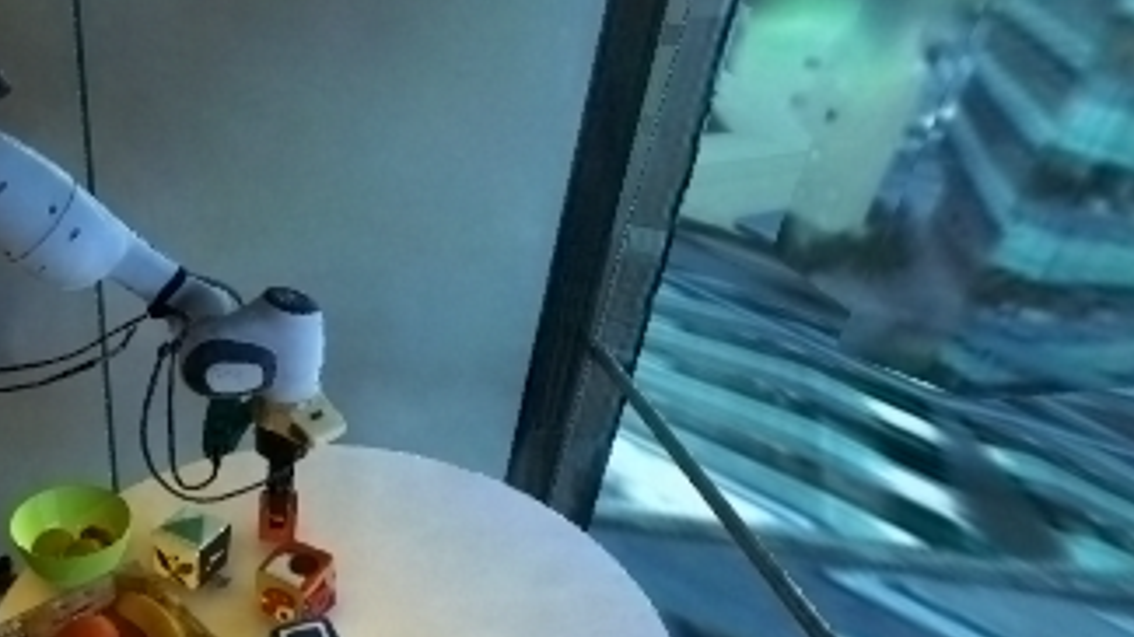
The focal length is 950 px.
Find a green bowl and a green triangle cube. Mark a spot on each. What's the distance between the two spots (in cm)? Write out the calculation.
Green bowl: at (29, 519), depth ≈ 127.9 cm
Green triangle cube: at (176, 558), depth ≈ 126.2 cm
Gap across the image ≈ 21.0 cm
Depth gap = 127.9 − 126.2 = 1.7 cm
Distance = √(gap across the image² + depth gap²) = √(21.0² + 1.7²) = 21.1 cm
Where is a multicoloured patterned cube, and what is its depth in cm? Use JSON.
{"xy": [295, 572], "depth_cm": 122.9}
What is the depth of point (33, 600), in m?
1.242
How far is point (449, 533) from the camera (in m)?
1.464
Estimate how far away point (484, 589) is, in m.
1.372
